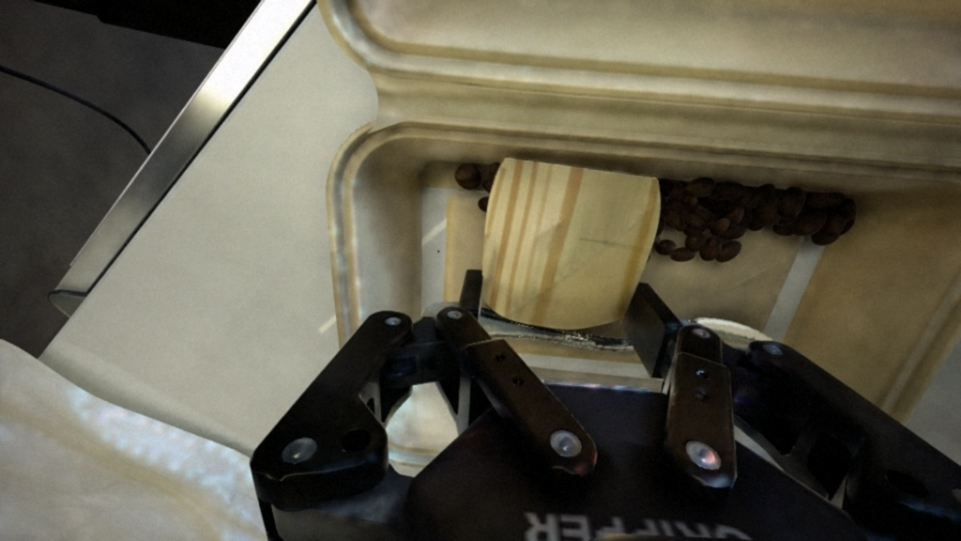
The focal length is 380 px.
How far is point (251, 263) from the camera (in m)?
0.194
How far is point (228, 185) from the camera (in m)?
0.179
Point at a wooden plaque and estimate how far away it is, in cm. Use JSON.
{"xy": [540, 259], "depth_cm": 14.9}
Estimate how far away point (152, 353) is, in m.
0.219
